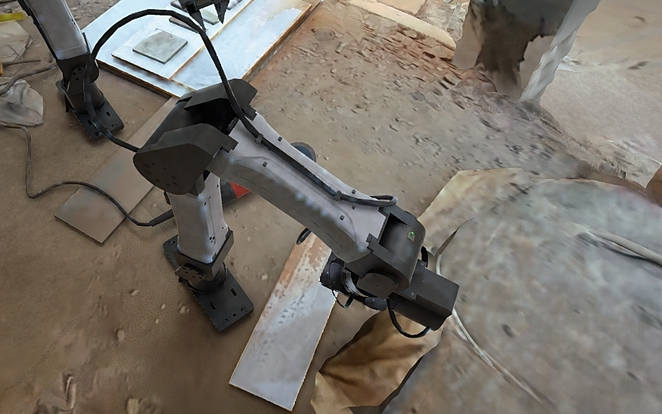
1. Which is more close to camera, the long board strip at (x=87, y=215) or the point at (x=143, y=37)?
It looks like the long board strip at (x=87, y=215) is nearer.
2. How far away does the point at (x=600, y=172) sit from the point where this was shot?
Close to 100.1 cm.
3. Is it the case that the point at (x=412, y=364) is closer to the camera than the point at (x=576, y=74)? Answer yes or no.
yes
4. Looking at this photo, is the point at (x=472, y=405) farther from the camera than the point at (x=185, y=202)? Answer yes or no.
yes
